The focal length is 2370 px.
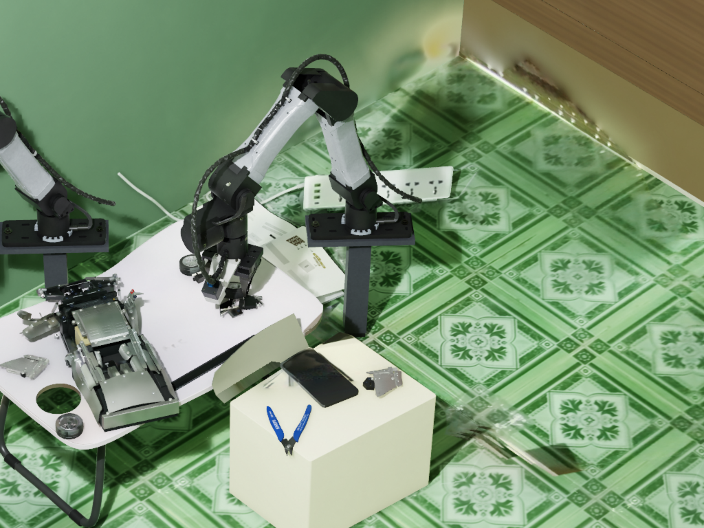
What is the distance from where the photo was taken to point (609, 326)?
4877 mm

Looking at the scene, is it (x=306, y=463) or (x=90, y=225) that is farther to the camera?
(x=90, y=225)

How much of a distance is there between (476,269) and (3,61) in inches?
44.22

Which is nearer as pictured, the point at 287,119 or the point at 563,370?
the point at 287,119

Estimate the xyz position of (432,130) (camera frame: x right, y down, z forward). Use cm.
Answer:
(18.2, -30.2, 535.9)

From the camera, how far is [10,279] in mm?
4829

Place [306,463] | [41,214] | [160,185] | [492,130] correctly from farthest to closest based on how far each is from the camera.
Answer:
1. [492,130]
2. [160,185]
3. [41,214]
4. [306,463]

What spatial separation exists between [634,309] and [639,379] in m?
0.21

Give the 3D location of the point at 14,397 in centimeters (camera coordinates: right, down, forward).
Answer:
(-60.9, 24.0, 427.8)

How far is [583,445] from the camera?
4611 mm

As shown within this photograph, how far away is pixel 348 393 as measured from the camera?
4.35 meters

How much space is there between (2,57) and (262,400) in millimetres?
824

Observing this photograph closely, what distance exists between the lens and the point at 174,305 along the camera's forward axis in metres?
4.48

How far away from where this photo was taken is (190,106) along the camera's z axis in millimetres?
4964

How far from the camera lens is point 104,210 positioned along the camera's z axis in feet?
16.18

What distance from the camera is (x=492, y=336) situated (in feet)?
15.88

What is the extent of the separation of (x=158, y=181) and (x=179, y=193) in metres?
0.08
